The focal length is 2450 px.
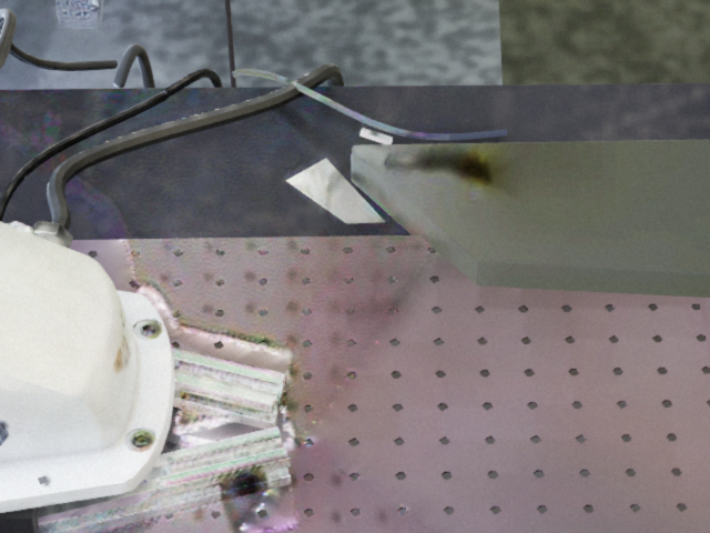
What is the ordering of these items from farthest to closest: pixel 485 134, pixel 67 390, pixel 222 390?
pixel 485 134 → pixel 222 390 → pixel 67 390

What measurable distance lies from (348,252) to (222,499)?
205 millimetres

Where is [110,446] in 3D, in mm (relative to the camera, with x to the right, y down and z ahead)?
(-131, 97, 1314)

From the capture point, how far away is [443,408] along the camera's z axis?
4.622ft

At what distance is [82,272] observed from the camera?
4.328ft

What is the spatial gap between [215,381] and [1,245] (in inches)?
6.44

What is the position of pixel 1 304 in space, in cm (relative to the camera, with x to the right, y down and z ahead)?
(-18.2, 2.0, 126.6)

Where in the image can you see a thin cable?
(194, 76)

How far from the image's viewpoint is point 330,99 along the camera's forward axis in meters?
1.57

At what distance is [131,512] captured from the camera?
4.418 ft

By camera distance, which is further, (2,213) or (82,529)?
(2,213)

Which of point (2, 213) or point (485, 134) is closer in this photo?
point (2, 213)

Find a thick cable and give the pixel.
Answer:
(199, 123)

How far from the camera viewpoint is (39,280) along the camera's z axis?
1290mm

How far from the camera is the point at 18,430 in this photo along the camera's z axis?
128.9 centimetres

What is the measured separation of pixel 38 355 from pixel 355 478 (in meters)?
0.21

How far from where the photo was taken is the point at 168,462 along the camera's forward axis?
1.35 metres

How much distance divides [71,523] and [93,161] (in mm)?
261

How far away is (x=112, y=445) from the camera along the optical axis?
51.74 inches
